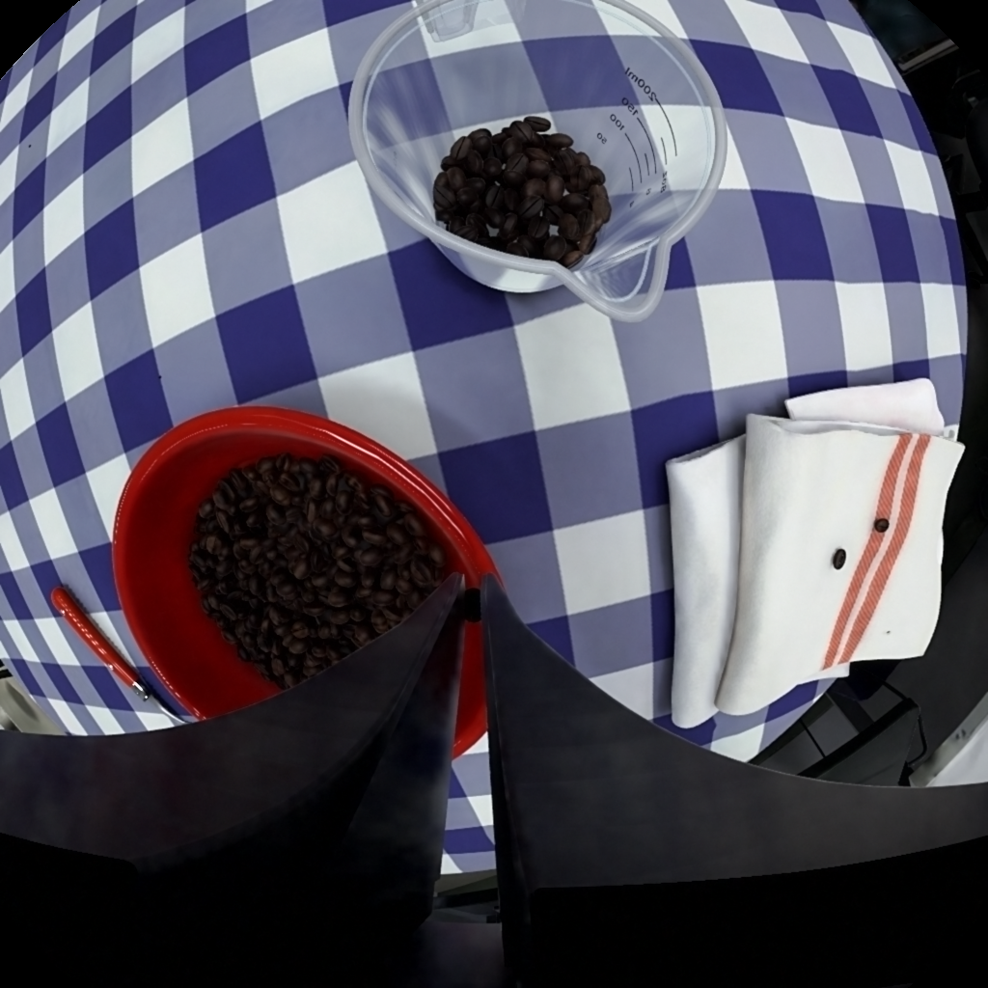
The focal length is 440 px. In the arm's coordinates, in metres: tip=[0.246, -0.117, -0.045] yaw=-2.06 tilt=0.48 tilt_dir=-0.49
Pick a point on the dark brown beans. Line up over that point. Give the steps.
Dark brown beans: pixel (332, 538)
Going straight down, the gripper lands at: (475, 554)
Gap right in the picture ≈ -0.058 m
Gap up in the picture ≈ -0.013 m, after correcting for the viewing angle (in raw pixels, the point is above the landing spot)
Picture right, in the arm's axes = (cos(yaw), sin(yaw)) = (cos(-2.06), sin(-2.06)) = (-0.470, -0.883)
Picture up, in the arm's axes = (-sin(yaw), cos(yaw)) = (0.883, -0.470)
Move = gap right × picture right + gap up × picture up = -0.058 × (-0.470, -0.883) + (-0.013) × (0.883, -0.470) = (0.016, 0.057) m
Goal = tip + move = (0.246, -0.117) + (0.016, 0.057) = (0.262, -0.060) m
Distance to move = √(0.016² + 0.057²) = 0.059 m
Lined up already (within 0.02 m)? 0.059 ≥ 0.02, so no
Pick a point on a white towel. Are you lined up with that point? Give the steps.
White towel: pixel (801, 478)
Going straight down, the gripper lands at: (475, 554)
Gap right in the picture ≈ 0.117 m
Gap up in the picture ≈ 0.019 m
Picture right, in the arm's axes = (cos(yaw), sin(yaw)) = (cos(-2.06), sin(-2.06)) = (-0.470, -0.883)
Picture up, in the arm's axes = (-sin(yaw), cos(yaw)) = (0.883, -0.470)
Move = gap right × picture right + gap up × picture up = 0.117 × (-0.470, -0.883) + 0.019 × (0.883, -0.470) = (-0.038, -0.112) m
Goal = tip + move = (0.246, -0.117) + (-0.038, -0.112) = (0.208, -0.229) m
Distance to move = √((-0.038)² + (-0.112)²) = 0.118 m
Lined up (within 0.02 m)? 0.118 ≥ 0.02, so no
